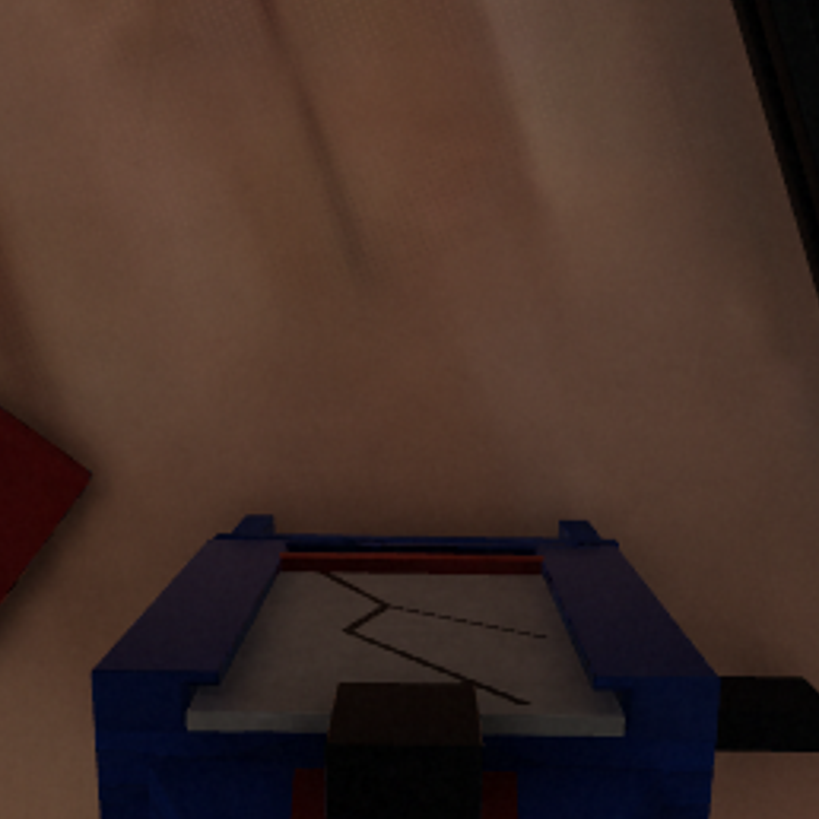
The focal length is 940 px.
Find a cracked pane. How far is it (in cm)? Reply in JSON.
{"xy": [398, 731], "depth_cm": 10.9}
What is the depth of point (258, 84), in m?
0.21
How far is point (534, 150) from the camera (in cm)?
21.7
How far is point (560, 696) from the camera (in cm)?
12.7
